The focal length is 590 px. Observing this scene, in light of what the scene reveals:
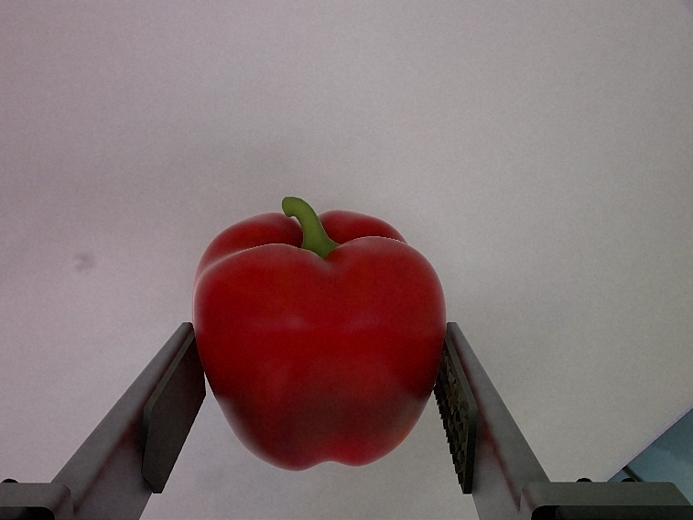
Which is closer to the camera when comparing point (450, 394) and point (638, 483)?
point (638, 483)

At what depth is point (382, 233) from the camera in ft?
0.62

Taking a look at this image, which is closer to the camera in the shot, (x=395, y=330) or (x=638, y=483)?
(x=638, y=483)

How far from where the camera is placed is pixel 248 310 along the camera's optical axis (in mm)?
154

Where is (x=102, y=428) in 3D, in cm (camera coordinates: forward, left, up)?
(12.9, 5.3, -3.7)

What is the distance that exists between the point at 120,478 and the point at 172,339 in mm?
53

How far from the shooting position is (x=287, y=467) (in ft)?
0.59

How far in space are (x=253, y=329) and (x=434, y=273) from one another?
0.06 m

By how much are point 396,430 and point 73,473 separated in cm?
9.3

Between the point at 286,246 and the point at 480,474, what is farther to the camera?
the point at 286,246

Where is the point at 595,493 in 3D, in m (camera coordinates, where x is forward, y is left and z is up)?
(0.100, -0.042, -0.040)

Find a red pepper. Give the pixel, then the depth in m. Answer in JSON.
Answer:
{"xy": [294, 331], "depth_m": 0.151}

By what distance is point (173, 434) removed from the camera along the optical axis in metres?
0.16

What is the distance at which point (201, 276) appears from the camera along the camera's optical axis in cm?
16.9

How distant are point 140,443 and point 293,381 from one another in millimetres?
40

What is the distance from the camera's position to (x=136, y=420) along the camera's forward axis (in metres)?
0.14

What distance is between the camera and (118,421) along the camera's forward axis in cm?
13.2

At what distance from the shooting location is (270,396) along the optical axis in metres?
0.16
